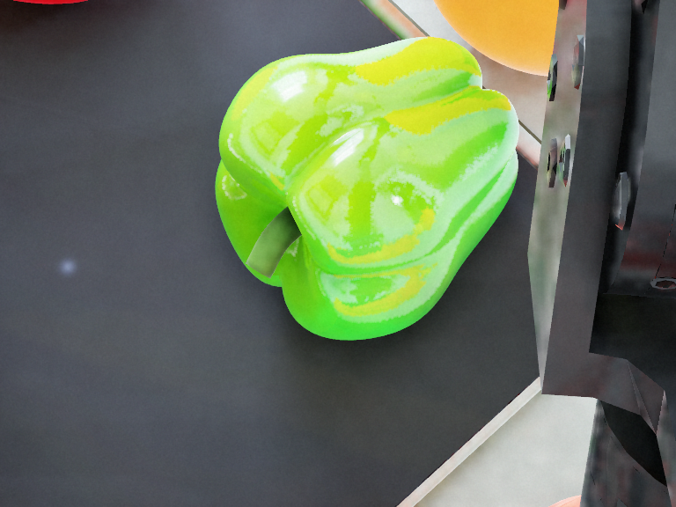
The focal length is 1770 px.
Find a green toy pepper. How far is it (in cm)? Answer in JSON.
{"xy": [428, 161], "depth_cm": 41.0}
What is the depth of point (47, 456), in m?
0.45
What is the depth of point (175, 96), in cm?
48.9
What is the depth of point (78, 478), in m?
0.45
